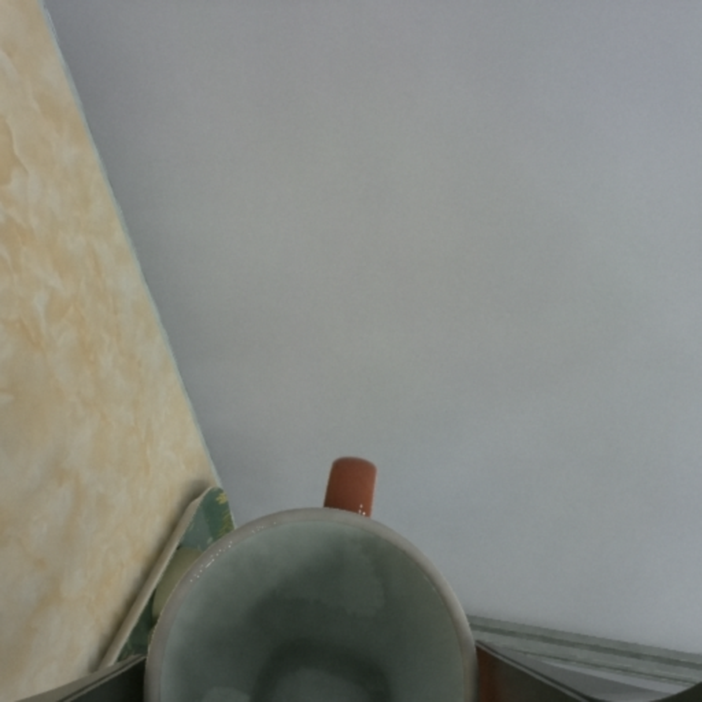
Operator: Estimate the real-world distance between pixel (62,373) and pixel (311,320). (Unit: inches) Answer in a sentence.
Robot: The straight-line distance between pixel (62,373) and pixel (311,320) is 8 inches.
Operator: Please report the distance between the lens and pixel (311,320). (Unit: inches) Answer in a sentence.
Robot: In camera coordinates, pixel (311,320) has a depth of 22 inches.
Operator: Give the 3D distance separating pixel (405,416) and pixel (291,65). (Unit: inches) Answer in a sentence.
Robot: The Euclidean distance from pixel (405,416) to pixel (291,65) measures 13 inches.
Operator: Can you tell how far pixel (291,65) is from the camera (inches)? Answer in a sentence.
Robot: By my estimate, pixel (291,65) is 16 inches from the camera.
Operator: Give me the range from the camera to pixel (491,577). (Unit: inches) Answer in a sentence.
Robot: In camera coordinates, pixel (491,577) has a depth of 30 inches.
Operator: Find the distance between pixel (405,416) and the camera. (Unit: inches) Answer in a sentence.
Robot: The scene depth at pixel (405,416) is 24 inches.
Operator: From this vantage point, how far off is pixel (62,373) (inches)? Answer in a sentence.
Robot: Pixel (62,373) has a depth from the camera of 17 inches.
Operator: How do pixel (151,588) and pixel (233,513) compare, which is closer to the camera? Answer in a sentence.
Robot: In the comparison between pixel (151,588) and pixel (233,513), the closer to the camera is pixel (151,588).
